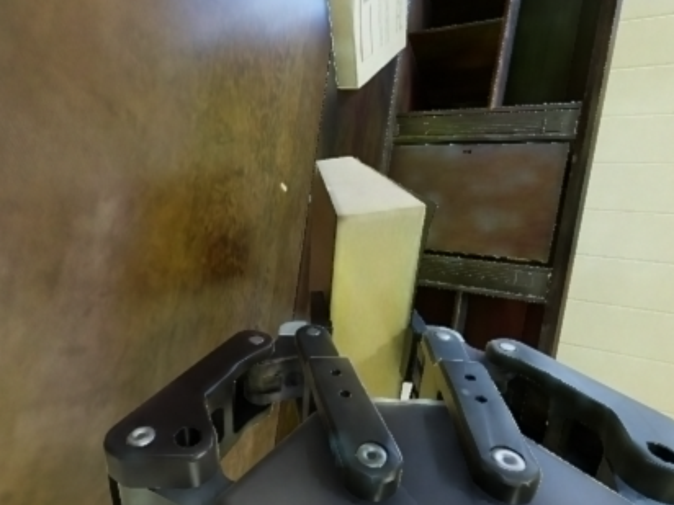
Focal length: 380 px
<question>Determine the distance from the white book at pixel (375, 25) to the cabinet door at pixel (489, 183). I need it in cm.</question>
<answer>25.8 centimeters</answer>
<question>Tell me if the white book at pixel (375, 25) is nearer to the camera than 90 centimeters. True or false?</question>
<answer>true</answer>
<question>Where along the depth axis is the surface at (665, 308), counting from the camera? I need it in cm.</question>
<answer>73.3 centimeters</answer>
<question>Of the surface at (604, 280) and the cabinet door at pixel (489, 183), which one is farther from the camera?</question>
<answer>the surface at (604, 280)</answer>
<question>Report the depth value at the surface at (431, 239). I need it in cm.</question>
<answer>58.6 centimeters</answer>
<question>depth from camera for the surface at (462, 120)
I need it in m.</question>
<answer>0.590 meters</answer>
